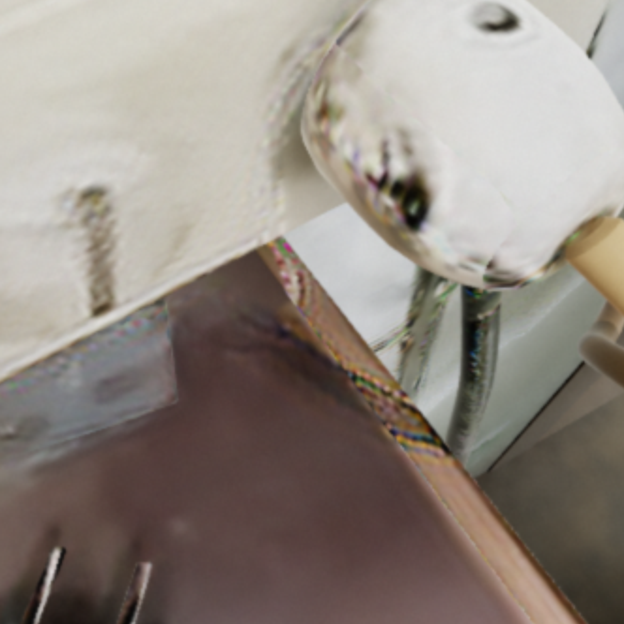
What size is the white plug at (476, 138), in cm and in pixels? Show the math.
Physical span ≈ 3.8 cm
Edges: (353, 16), (575, 237)
Span in pixels = √((575 - 353)² + (237 - 16)²) = 313 px
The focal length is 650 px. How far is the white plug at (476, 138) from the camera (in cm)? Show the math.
Distance = focal length × physical span / span in pixels = 650 × 3.8 / 313 = 7.9 cm
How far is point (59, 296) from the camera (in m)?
0.100
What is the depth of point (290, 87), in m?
0.092
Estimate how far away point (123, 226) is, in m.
0.096
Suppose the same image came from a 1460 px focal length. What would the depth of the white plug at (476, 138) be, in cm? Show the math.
Distance = focal length × physical span / span in pixels = 1460 × 3.8 / 313 = 17.7 cm
